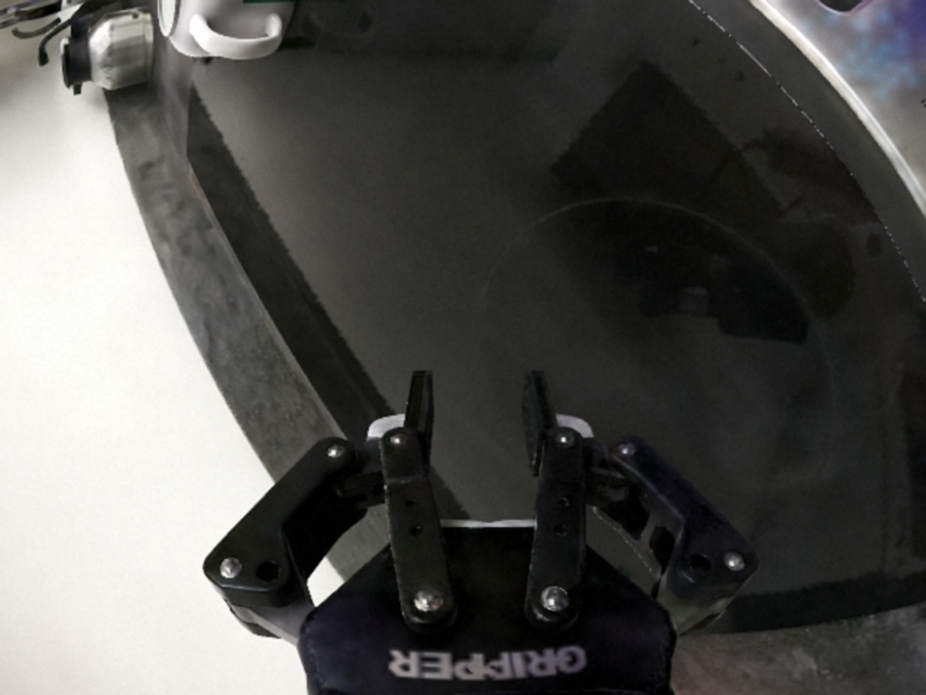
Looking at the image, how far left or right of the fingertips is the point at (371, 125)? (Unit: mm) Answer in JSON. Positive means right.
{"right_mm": -65}
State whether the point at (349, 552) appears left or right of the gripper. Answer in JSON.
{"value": "left"}
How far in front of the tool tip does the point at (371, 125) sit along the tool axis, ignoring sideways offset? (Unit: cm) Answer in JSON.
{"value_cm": 14.9}
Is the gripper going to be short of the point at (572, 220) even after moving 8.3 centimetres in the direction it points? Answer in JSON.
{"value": false}
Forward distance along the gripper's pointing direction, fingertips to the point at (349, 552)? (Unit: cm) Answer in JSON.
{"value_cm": 16.3}
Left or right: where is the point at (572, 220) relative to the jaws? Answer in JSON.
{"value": "right"}
